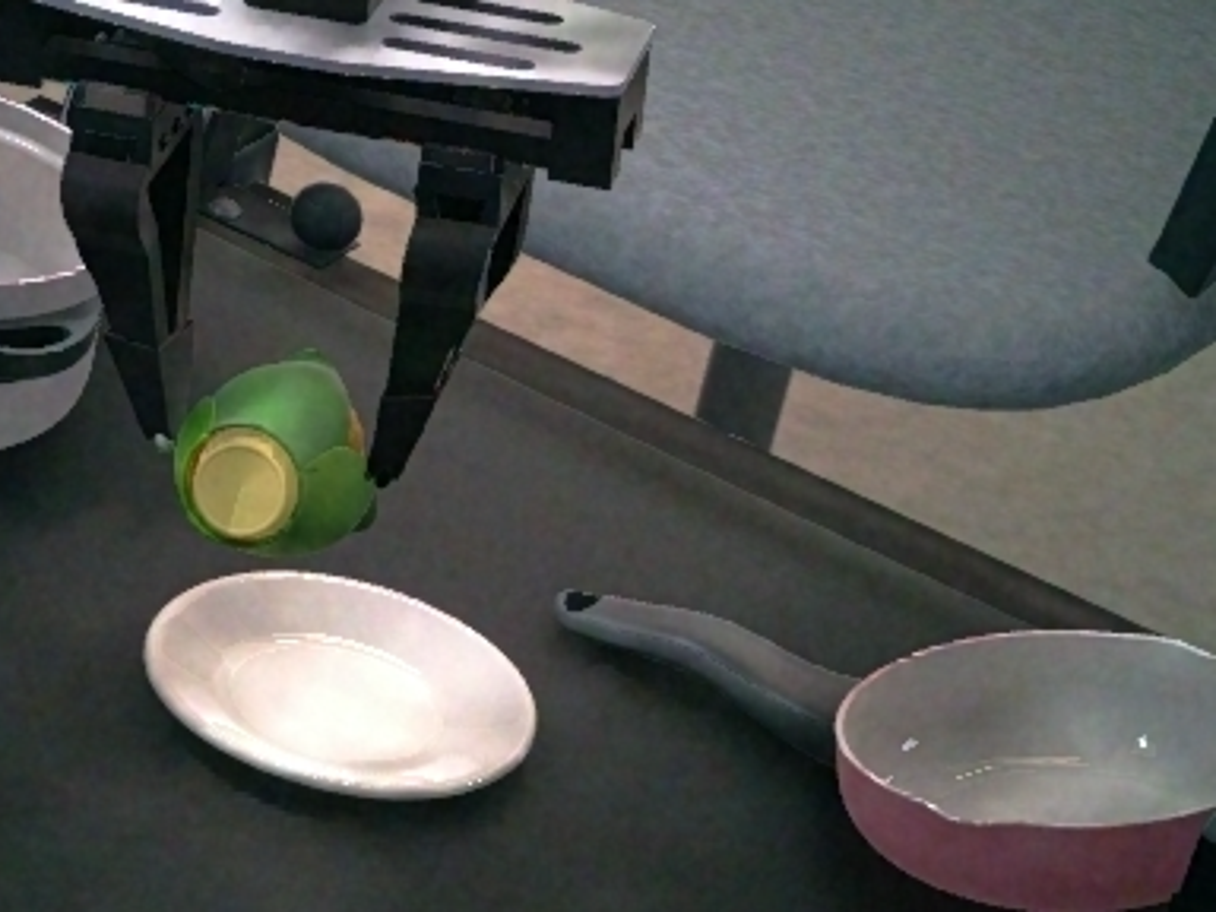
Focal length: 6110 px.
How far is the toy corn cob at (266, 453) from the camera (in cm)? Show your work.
Real size ~ 4.5 cm
Edges: (236, 377), (306, 553)
Apparent size = sqrt((306 - 236)**2 + (553 - 377)**2) = 189 px
Depth = focal length * real size / apparent size = 6110 * 4.5 / 189 = 145.5 cm
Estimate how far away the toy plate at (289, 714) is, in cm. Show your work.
Real size ~ 9.9 cm
Edges: (145, 636), (534, 734)
Apparent size = sqrt((534 - 145)**2 + (734 - 636)**2) = 401 px
Depth = focal length * real size / apparent size = 6110 * 9.9 / 401 = 150.8 cm
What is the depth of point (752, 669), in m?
1.54
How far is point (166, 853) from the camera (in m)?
1.45
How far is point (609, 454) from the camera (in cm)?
166.5
